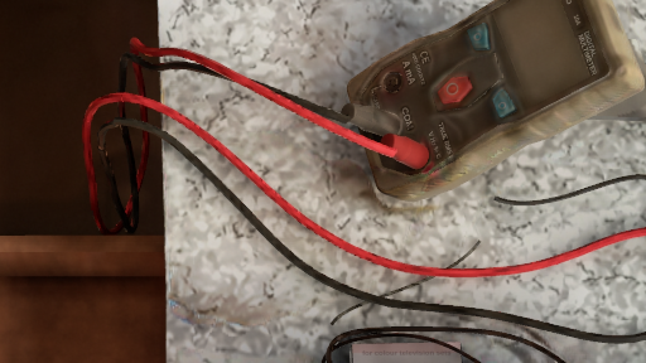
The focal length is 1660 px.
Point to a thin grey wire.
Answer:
[515, 203]

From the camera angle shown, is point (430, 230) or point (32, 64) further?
point (32, 64)

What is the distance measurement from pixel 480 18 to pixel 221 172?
4.90 inches

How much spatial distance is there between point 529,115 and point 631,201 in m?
0.080

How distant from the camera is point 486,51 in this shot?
0.648 metres

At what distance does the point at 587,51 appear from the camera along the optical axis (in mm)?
624

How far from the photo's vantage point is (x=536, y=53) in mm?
636

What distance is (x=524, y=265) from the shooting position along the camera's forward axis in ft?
2.190

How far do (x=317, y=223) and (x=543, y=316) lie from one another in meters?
0.099

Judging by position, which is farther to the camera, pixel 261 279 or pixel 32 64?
pixel 32 64

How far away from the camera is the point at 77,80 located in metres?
1.550

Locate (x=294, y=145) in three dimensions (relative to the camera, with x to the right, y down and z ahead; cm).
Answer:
(-1.2, -1.5, 69.1)

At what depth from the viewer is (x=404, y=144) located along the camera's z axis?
2.102 ft

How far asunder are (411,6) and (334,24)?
0.035m

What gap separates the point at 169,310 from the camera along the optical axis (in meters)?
0.660

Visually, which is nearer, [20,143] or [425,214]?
[425,214]

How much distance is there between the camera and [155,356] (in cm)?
76.5

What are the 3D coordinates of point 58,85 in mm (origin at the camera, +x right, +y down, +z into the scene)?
(-247, -90, 1547)
